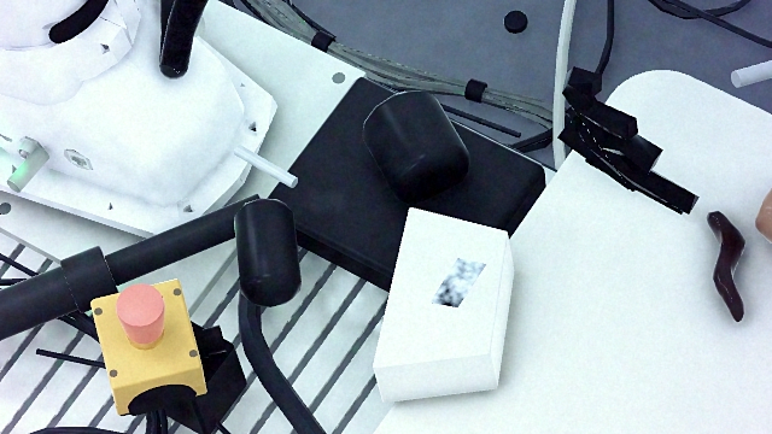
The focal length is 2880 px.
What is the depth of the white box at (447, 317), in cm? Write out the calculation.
Actual span ≈ 11.8 cm
Endpoints: (430, 396), (470, 221)
Span in the image = √((470 − 430)² + (396 − 221)²) = 180 px
Depth = focal length × actual span / span in the image = 2880 × 11.8 / 180 = 188.8 cm
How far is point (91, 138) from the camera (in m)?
1.986
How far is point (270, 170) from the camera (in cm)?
196.6
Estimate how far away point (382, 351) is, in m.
1.864
